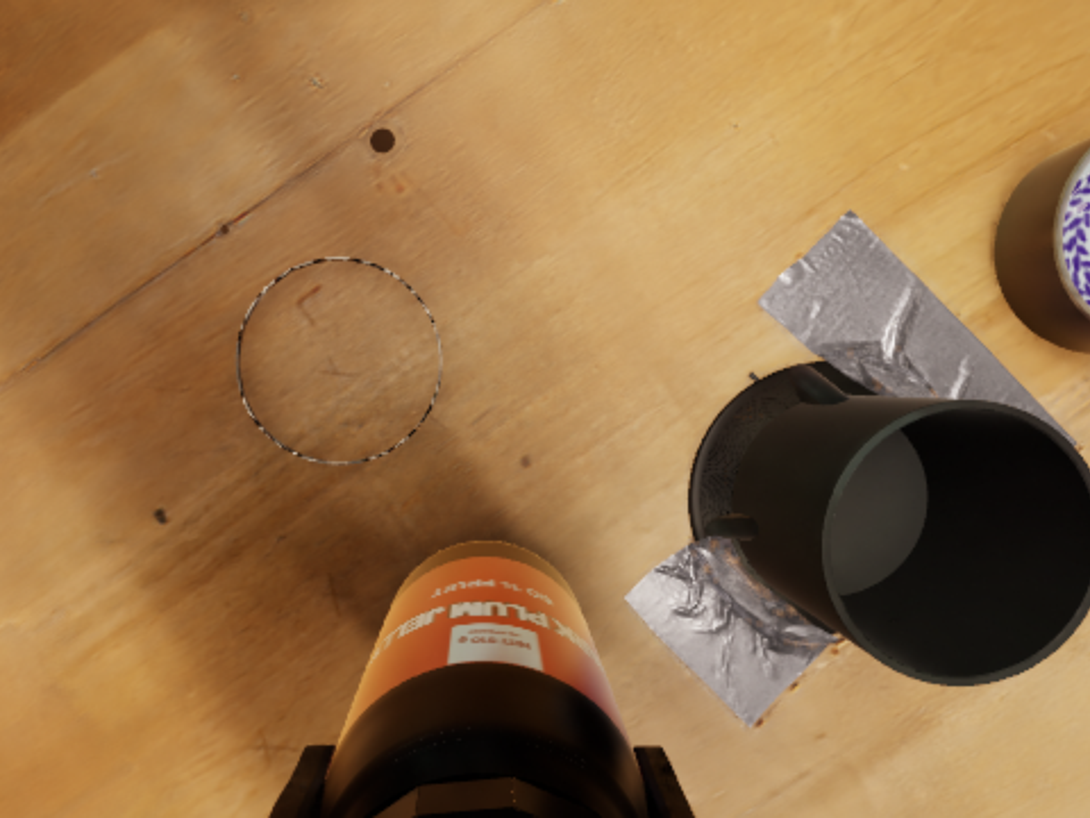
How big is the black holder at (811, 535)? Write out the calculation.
Actual span ≈ 16.5 cm
Edge pixels: (701, 679), (1007, 372)
Apparent span = √((1007 − 701)² + (679 − 372)²) = 433 px
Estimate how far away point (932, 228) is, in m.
0.229
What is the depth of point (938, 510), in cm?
22.3
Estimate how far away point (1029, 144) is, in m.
0.228
